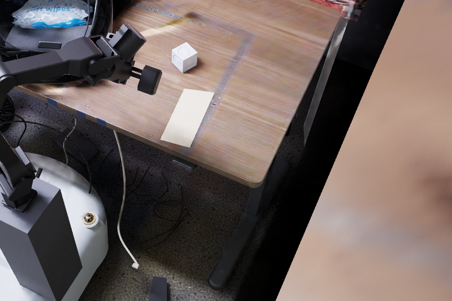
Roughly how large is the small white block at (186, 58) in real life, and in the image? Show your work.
Actual span ≈ 7.9 cm
Edge pixels: (175, 48), (194, 66)
Span in pixels = sqrt((194 - 175)^2 + (66 - 48)^2) = 26 px
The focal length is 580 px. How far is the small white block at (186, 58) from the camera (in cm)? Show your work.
Distance = focal length * actual span / span in pixels = 580 * 7.9 / 26 = 176.2 cm
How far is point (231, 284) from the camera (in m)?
2.205
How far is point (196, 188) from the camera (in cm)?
244.1
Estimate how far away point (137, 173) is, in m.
2.476
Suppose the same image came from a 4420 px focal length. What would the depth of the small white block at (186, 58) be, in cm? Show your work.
Distance = focal length * actual span / span in pixels = 4420 * 7.9 / 26 = 1343.0 cm
